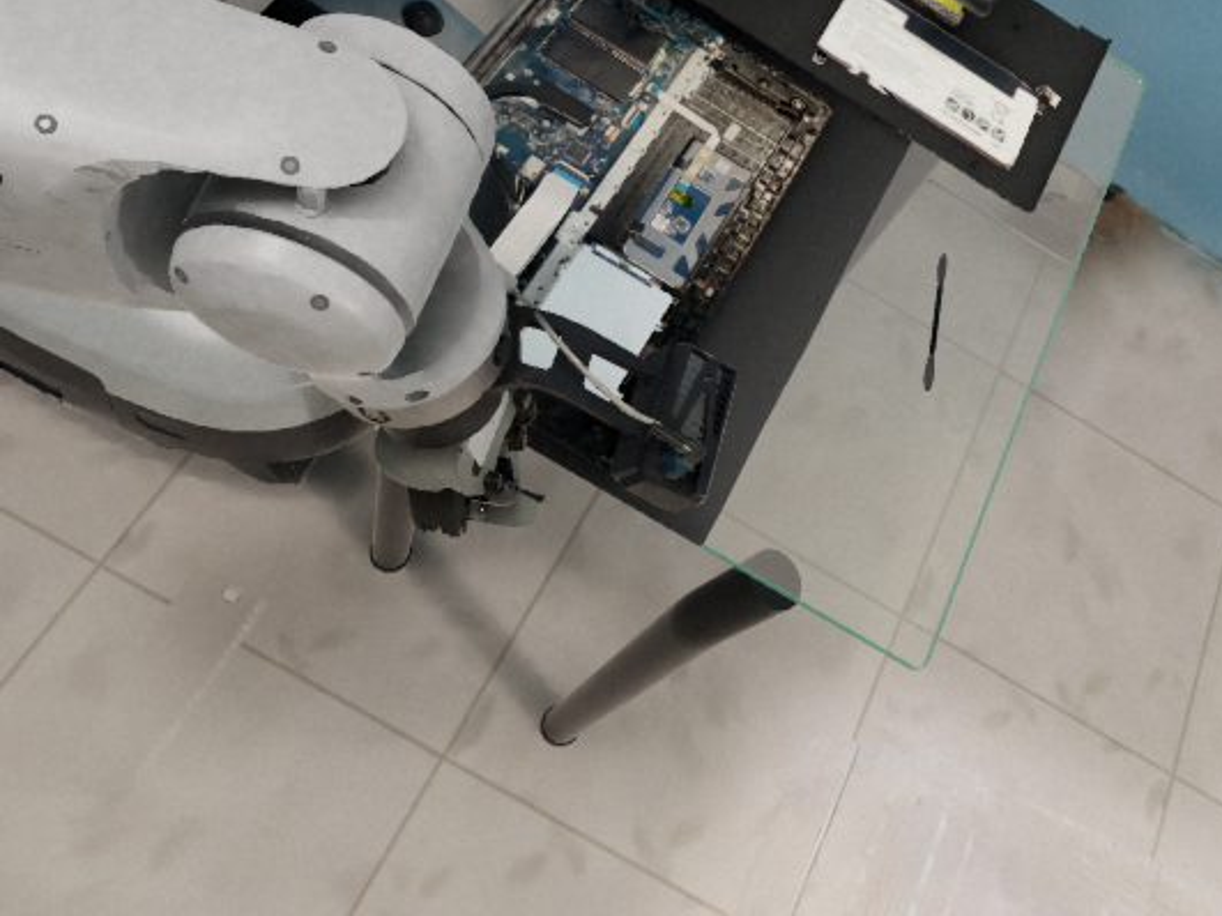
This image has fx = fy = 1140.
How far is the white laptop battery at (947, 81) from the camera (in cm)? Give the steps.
Physical span: about 19.2 cm
Edges: (833, 16), (1028, 128)
Span in pixels = sqrt((1028 - 833)^2 + (128 - 16)^2) = 225 px
Distance = focal length * physical span / span in pixels = 1140 * 19.2 / 225 = 97.3 cm
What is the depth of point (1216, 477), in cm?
185.8
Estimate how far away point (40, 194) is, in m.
0.310
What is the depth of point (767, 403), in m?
0.800
